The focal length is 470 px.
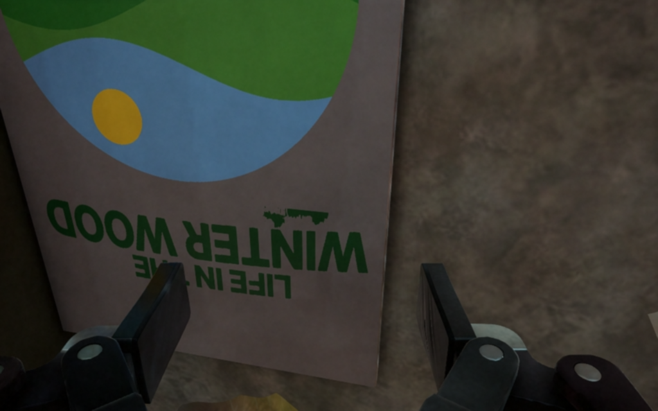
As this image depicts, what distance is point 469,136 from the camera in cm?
14.9

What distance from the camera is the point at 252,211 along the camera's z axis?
17.2 centimetres

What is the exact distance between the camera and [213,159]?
0.167 metres

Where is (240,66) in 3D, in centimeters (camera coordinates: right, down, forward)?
(-2.9, -4.5, 15.1)

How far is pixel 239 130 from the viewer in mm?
160

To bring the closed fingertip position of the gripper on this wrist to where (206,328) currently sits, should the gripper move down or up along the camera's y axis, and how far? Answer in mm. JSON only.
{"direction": "down", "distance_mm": 30}

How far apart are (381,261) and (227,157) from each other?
66 mm

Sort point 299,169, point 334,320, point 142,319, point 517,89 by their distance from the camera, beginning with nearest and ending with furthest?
1. point 142,319
2. point 517,89
3. point 299,169
4. point 334,320

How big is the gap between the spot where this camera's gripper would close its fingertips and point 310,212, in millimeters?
22

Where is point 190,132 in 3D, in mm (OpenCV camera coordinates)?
(-49, -26, 165)

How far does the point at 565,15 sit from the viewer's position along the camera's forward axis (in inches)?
5.09

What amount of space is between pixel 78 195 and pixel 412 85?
0.138 metres

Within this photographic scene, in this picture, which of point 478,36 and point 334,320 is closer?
point 478,36

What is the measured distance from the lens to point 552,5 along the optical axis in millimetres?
129

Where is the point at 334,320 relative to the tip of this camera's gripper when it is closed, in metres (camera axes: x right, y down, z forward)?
(0.011, 0.022, 0.026)

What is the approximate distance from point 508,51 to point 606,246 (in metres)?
0.071

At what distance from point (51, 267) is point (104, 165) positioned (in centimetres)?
6.5

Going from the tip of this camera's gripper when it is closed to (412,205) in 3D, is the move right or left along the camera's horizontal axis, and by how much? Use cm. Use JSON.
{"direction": "right", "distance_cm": 3.8}

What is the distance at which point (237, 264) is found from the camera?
184 mm

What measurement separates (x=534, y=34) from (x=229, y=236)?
0.123 metres

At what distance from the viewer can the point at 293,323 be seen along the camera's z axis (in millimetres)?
189

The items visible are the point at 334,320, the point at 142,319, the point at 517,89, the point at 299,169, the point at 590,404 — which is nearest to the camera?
the point at 590,404

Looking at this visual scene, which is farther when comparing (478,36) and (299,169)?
(299,169)

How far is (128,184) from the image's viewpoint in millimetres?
181

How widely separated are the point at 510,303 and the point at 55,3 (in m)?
0.189

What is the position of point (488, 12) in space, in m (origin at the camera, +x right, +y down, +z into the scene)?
(0.045, -0.055, 0.133)
